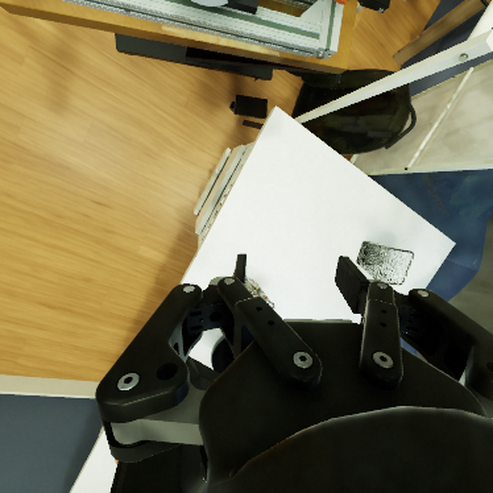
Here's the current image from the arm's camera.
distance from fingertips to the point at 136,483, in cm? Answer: approx 34.0 cm
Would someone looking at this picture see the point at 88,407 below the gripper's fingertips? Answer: Yes.
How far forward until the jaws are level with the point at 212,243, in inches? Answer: About 15.5 in along the axis.
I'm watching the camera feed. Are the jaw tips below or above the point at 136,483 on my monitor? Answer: In the shot, the jaw tips are above the point at 136,483.
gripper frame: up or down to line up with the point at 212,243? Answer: It's down.
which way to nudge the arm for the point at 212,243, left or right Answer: For the point at 212,243, it's left.
